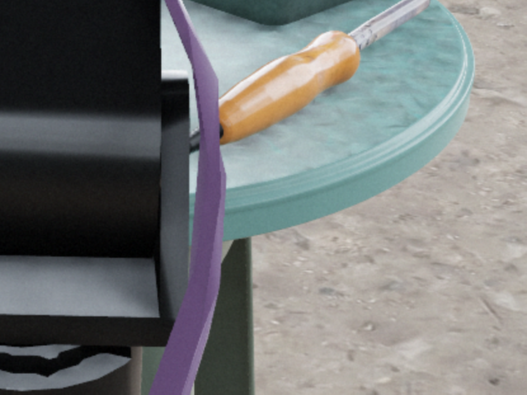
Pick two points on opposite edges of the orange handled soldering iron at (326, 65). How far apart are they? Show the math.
Real size ≈ 2.2 cm
Edge pixels: (312, 40), (336, 84)
Apparent size = √((336 − 312)² + (84 − 40)²) = 50 px
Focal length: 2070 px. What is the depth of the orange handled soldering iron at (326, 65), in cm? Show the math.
Distance = focal length × real size ÷ apparent size = 2070 × 2.2 ÷ 50 = 91.1 cm
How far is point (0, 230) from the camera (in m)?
0.513
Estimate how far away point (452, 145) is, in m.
2.029
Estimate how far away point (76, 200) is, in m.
0.506
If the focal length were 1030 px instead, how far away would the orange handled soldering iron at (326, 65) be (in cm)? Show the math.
Distance = focal length × real size ÷ apparent size = 1030 × 2.2 ÷ 50 = 45.3 cm
